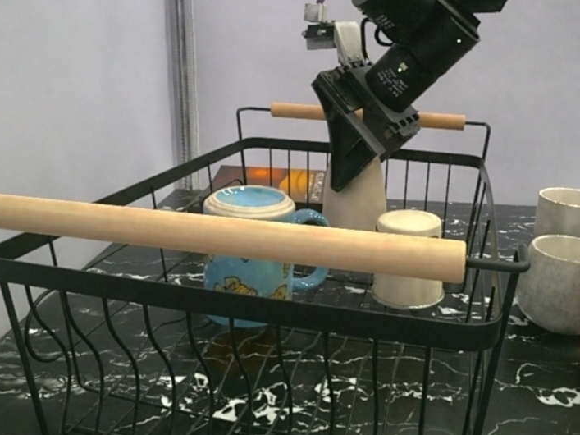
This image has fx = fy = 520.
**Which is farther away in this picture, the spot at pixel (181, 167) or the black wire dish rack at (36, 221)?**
The spot at pixel (181, 167).

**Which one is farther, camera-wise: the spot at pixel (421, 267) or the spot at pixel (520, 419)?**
The spot at pixel (520, 419).

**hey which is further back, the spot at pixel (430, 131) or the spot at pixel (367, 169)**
The spot at pixel (430, 131).

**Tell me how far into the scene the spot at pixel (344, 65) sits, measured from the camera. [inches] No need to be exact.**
21 in.

